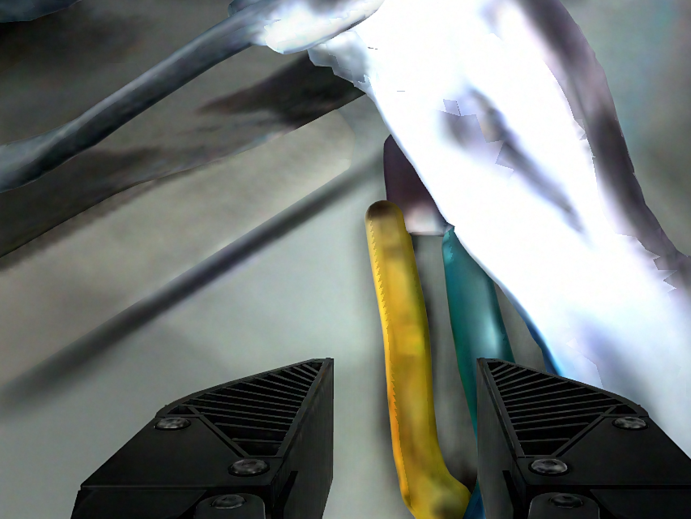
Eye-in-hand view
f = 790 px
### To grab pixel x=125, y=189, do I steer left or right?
left

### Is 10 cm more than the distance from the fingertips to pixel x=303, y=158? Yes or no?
yes

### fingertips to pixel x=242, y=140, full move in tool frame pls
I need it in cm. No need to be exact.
left 5, then up 6, then forward 4

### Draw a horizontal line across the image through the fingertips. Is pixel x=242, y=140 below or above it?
above

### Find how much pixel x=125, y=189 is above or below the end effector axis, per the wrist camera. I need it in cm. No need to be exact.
up 5

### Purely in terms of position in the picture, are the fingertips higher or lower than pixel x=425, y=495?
higher

